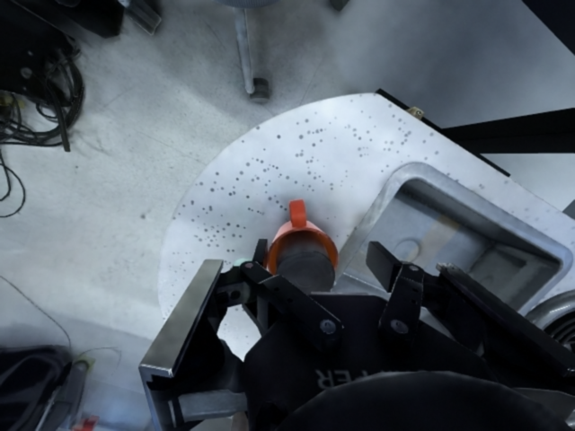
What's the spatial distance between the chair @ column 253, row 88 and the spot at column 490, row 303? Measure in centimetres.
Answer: About 66.3cm
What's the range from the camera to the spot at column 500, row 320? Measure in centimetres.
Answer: About 7.8cm
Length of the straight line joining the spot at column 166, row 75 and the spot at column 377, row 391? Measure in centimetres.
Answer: About 84.9cm
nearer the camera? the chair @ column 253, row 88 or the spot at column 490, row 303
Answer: The spot at column 490, row 303
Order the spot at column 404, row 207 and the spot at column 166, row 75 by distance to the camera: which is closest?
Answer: The spot at column 404, row 207
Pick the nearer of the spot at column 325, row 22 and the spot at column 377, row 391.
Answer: The spot at column 377, row 391
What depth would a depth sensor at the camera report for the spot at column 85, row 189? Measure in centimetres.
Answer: About 71.6cm
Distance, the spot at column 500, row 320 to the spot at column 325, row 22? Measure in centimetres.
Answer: About 81.2cm
